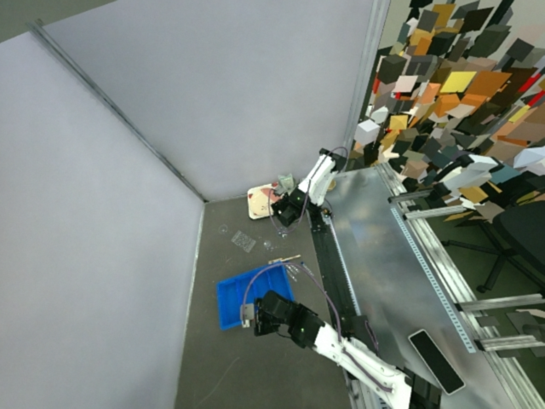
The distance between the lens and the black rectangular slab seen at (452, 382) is 0.59 metres.
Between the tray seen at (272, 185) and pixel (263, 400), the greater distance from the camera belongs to the tray seen at (272, 185).
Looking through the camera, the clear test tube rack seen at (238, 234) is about 1.01 metres away.
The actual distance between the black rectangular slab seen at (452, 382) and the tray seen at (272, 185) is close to 1.16 metres.
